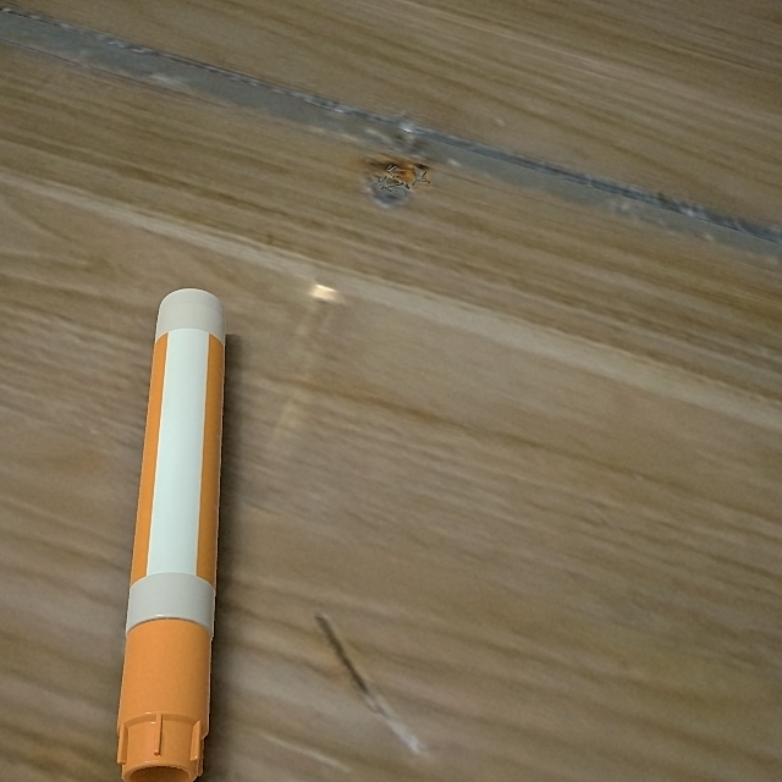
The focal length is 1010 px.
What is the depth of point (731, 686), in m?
0.234
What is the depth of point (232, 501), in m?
0.247
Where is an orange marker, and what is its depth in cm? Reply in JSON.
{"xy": [176, 561], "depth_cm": 21.3}
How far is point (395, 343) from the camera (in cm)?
29.0
